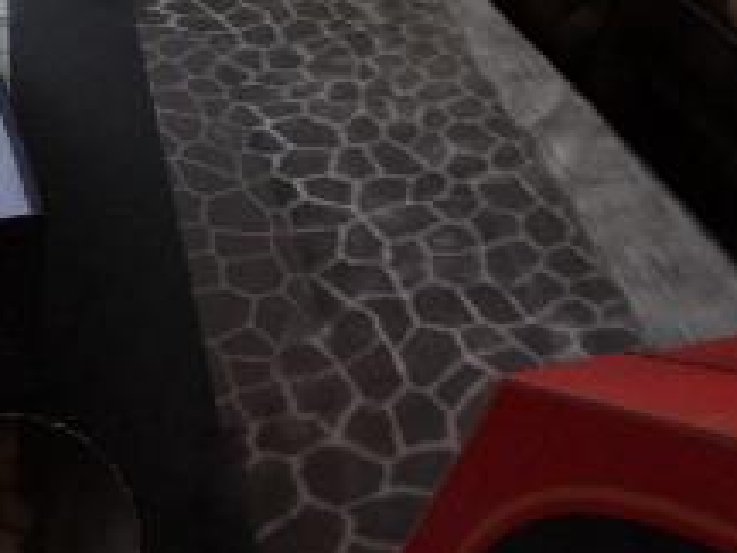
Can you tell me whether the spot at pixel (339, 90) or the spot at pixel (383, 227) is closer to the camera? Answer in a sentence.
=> Of the spot at pixel (339, 90) and the spot at pixel (383, 227), the lower depth value goes to the spot at pixel (383, 227).
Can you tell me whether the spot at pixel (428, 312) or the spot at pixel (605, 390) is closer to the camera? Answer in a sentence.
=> Of the spot at pixel (428, 312) and the spot at pixel (605, 390), the lower depth value goes to the spot at pixel (605, 390).
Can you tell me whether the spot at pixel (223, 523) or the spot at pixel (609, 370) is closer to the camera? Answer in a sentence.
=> Of the spot at pixel (223, 523) and the spot at pixel (609, 370), the lower depth value goes to the spot at pixel (609, 370).
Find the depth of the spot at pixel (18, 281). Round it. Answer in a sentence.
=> The distance from the camera to the spot at pixel (18, 281) is 32 cm.
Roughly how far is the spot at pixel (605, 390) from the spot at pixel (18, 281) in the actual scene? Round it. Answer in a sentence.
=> Taking depth into account, the spot at pixel (605, 390) and the spot at pixel (18, 281) are 21 cm apart.
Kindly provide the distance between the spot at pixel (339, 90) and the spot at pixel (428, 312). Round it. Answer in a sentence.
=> The spot at pixel (428, 312) lies at a distance from the spot at pixel (339, 90) of about 20 cm.
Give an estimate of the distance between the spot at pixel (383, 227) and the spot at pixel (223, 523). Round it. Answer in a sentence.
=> The Euclidean distance from the spot at pixel (383, 227) to the spot at pixel (223, 523) measures 21 cm.
